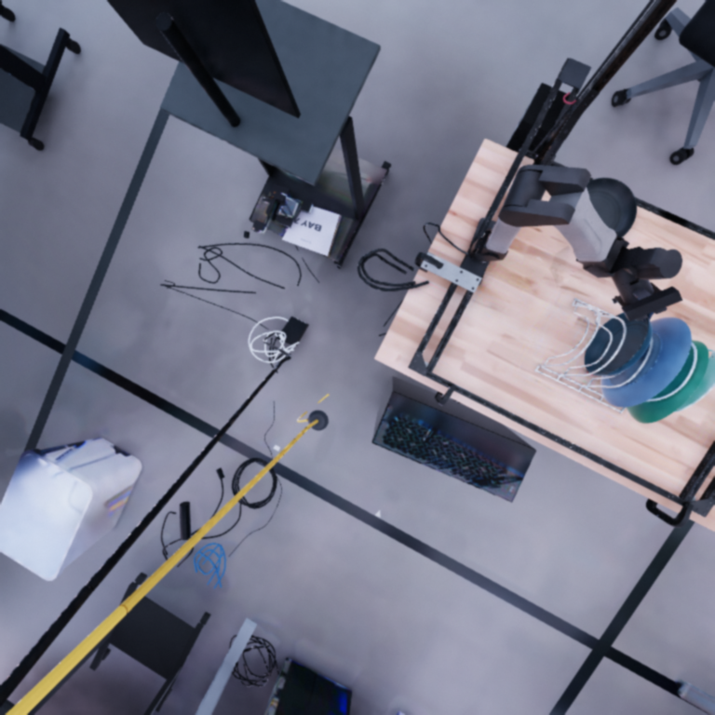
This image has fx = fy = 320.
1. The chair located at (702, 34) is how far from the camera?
46.3in
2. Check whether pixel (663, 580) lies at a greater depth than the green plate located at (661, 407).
Yes
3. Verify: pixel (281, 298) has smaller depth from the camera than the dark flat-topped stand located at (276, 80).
No
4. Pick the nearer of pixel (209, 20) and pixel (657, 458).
Pixel (209, 20)
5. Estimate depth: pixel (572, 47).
64.6in
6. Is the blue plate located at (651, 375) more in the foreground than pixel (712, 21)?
Yes
